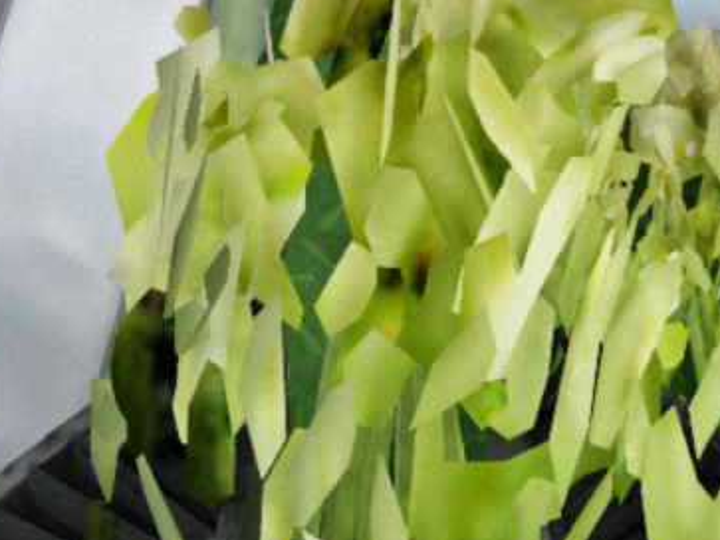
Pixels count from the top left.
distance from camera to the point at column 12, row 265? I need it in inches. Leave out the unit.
6.0
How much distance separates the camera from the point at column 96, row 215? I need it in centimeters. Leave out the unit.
15.2
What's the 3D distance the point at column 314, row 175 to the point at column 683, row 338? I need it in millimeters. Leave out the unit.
97
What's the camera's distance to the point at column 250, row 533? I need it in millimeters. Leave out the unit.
73
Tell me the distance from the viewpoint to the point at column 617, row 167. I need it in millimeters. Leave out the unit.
169
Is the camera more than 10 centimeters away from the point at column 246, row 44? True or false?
true
